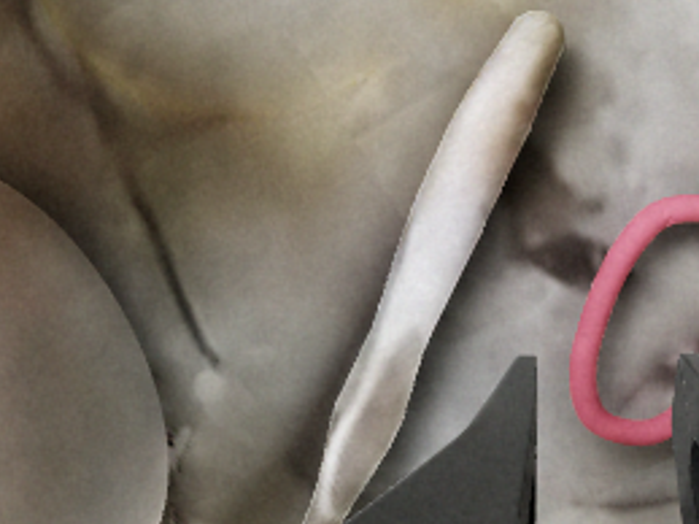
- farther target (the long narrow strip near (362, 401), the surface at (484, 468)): the long narrow strip near (362, 401)
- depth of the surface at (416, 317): 12.8 centimeters
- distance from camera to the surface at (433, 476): 6.8 centimeters
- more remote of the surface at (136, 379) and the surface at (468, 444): the surface at (136, 379)
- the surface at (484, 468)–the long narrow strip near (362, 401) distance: 6.5 centimeters
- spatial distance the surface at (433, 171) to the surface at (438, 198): 0.5 centimeters
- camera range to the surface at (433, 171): 12.2 centimeters
